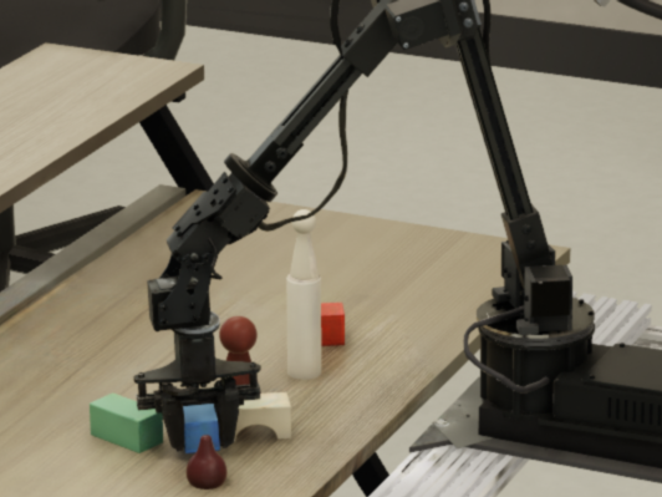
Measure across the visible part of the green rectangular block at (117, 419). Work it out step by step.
True size: about 6.5 cm
Edges: (89, 409), (162, 436)
Apparent size = sqrt((162 - 89)^2 + (436 - 409)^2) = 78 px
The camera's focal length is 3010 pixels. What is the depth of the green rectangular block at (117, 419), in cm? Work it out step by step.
Depth = focal length * true size / apparent size = 3010 * 6.5 / 78 = 250.8 cm
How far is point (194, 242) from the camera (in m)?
2.368
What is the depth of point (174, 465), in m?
2.441
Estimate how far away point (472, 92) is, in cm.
237.6
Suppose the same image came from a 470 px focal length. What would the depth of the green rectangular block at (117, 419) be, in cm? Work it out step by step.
Depth = focal length * true size / apparent size = 470 * 6.5 / 78 = 39.2 cm
